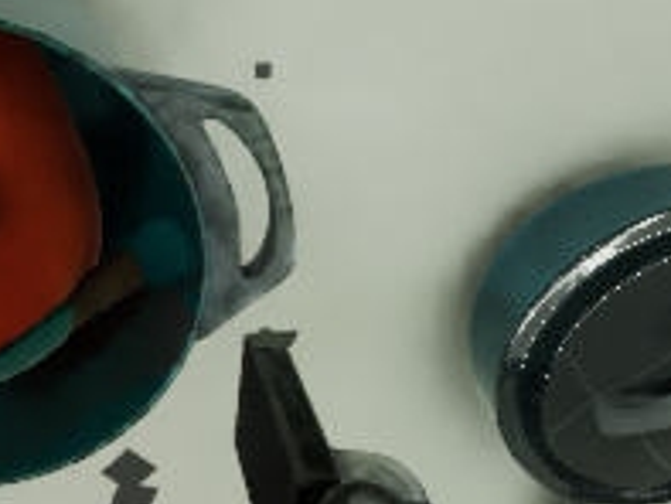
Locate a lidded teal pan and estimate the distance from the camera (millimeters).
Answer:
(631,383), 303 millimeters

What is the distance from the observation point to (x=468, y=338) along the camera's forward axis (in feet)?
1.038

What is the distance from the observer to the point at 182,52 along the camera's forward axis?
249mm

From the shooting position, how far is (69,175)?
0.203 meters

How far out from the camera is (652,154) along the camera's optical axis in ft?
1.019

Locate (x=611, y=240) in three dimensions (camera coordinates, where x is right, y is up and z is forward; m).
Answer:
(0.071, 0.004, 0.283)

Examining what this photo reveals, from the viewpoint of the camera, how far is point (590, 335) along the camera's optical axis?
0.955ft

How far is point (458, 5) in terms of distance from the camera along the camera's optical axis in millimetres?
268

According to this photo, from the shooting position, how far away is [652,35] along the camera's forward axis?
29.1cm

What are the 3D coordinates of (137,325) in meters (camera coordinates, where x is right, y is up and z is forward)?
(-0.051, -0.019, 0.223)

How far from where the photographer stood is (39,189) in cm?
19.1
